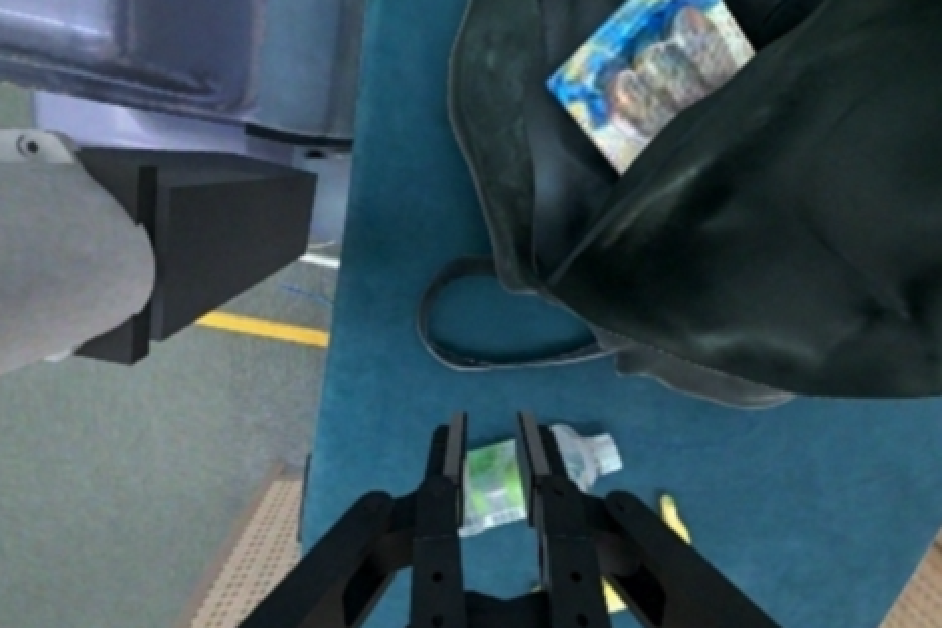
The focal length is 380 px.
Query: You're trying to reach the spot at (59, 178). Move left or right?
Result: From what I can see, left.
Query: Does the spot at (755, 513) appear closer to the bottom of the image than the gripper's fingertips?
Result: Yes.
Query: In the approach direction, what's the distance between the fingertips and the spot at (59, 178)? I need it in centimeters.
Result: Estimated 13.0 centimeters.
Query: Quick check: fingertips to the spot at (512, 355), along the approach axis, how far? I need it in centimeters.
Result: About 18.7 centimeters.
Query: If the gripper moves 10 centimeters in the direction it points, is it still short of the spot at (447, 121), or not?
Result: yes
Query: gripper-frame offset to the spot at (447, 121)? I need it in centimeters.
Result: In the gripper's own frame, the offset from the fingertips to the spot at (447, 121) is 2.9 centimeters to the left, 14.8 centimeters up and 17.8 centimeters forward.
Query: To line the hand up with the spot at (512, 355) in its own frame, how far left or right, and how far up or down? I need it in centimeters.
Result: It's 2.7 centimeters to the right and 5.7 centimeters down in the gripper's frame.
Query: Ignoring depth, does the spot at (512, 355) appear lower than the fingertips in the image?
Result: No.
